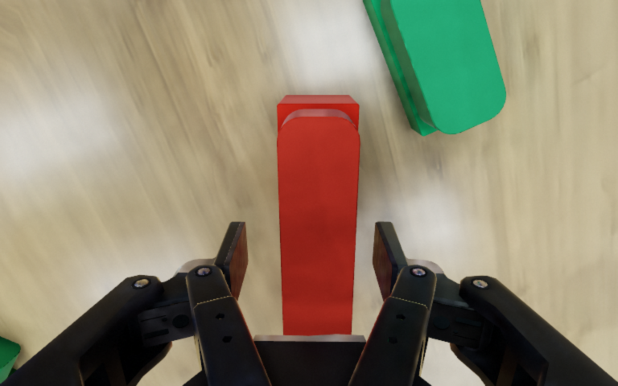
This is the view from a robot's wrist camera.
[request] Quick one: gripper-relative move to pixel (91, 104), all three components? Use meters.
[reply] left: 0.106 m, up: 0.060 m and forward: 0.027 m
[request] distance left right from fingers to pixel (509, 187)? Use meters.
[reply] right: 0.103 m
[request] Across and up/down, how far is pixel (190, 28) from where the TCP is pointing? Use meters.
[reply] left: 0.054 m and up: 0.093 m
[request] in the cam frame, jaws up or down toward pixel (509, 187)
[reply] up
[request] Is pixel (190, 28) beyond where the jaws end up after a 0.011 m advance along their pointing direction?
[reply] yes
